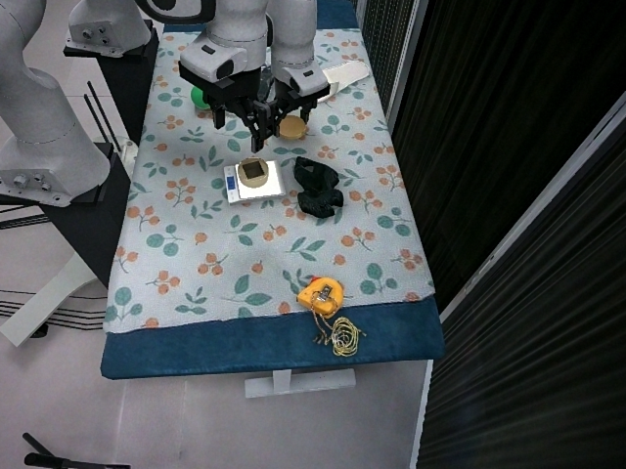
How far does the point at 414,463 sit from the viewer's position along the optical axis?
1217 mm

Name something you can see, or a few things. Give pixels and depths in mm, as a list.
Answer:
- digital scale (273, 189): 897 mm
- round tub (254, 172): 910 mm
- black crumpled cloth (315, 198): 889 mm
- yellow tape measure (328, 300): 744 mm

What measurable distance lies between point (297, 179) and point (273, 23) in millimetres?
311

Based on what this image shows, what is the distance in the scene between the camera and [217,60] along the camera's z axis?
572 mm

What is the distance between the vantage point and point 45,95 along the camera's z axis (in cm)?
69.3

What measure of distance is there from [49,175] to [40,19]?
11.02 inches

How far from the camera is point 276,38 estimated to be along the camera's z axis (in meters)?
0.773

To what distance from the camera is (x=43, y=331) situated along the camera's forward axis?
4.511 feet

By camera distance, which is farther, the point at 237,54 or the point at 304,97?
the point at 304,97

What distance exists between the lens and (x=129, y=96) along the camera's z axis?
124.9cm

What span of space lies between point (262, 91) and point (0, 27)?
1.890 ft

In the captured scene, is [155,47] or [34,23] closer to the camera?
[34,23]

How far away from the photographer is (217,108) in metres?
0.728

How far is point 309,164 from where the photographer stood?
950mm

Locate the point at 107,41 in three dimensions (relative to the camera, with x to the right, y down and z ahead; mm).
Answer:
(-547, -513, 1094)

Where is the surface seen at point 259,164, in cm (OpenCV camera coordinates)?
(-11.7, -15.3, 90.3)

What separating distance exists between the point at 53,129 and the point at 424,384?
1237mm

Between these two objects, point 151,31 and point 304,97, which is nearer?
point 304,97
